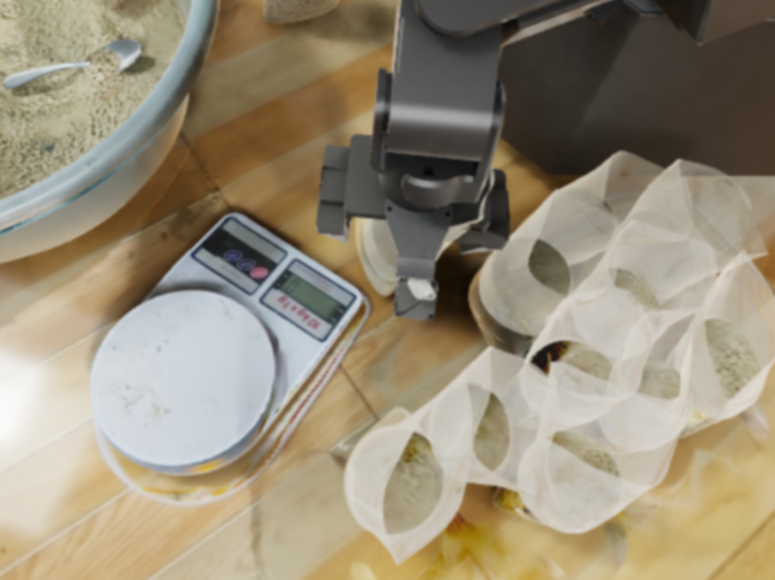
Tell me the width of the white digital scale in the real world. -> 14.2 centimeters.
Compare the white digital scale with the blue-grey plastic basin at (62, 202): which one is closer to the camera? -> The blue-grey plastic basin.
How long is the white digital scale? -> 21.3 centimeters.
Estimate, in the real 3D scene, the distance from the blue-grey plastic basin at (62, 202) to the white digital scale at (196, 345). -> 15.2 centimeters.
